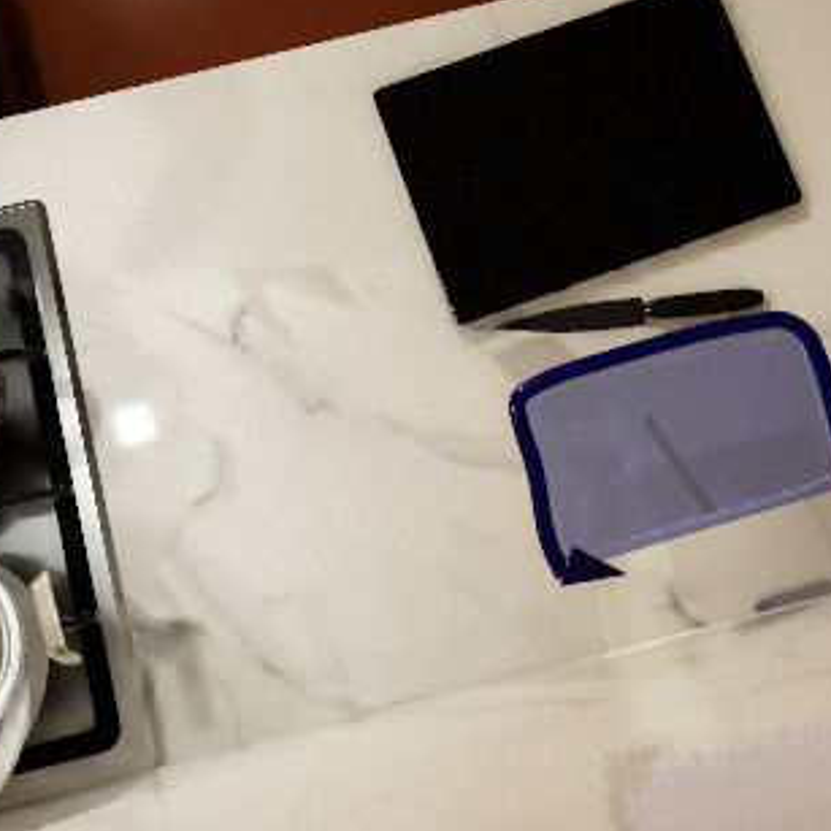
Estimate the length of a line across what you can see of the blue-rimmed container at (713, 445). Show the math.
Physical size ≈ 15.9 cm
Edge pixels: (651, 338), (707, 527)
Size in the image = sqrt((707 - 651)^2 + (527 - 338)^2) = 197 px
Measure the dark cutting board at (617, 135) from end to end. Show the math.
Physical size ≈ 32.9 cm
Edge pixels: (414, 209), (757, 85)
Size in the image = sqrt((757 - 414)^2 + (209 - 85)^2) = 365 px
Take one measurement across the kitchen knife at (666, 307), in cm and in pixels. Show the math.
Physical size ≈ 23.8 cm
Edge pixels: (493, 327), (762, 297)
Size in the image = sqrt((762 - 493)^2 + (327 - 297)^2) = 271 px
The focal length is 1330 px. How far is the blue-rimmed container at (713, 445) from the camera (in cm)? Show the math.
Distance = focal length * physical size / size in the image = 1330 * 15.9 / 197 = 107.3 cm
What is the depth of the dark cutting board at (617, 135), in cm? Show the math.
Distance = focal length * physical size / size in the image = 1330 * 32.9 / 365 = 119.9 cm
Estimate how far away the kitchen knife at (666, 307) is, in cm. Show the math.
Distance = focal length * physical size / size in the image = 1330 * 23.8 / 271 = 116.8 cm
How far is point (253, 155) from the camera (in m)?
1.201
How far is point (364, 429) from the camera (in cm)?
116.1
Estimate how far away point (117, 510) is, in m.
1.150
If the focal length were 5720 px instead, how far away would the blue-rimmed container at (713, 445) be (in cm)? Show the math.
Distance = focal length * physical size / size in the image = 5720 * 15.9 / 197 = 461.7 cm
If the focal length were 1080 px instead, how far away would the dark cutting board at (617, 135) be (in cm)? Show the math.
Distance = focal length * physical size / size in the image = 1080 * 32.9 / 365 = 97.3 cm
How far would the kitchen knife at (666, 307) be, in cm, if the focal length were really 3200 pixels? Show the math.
Distance = focal length * physical size / size in the image = 3200 * 23.8 / 271 = 281.0 cm
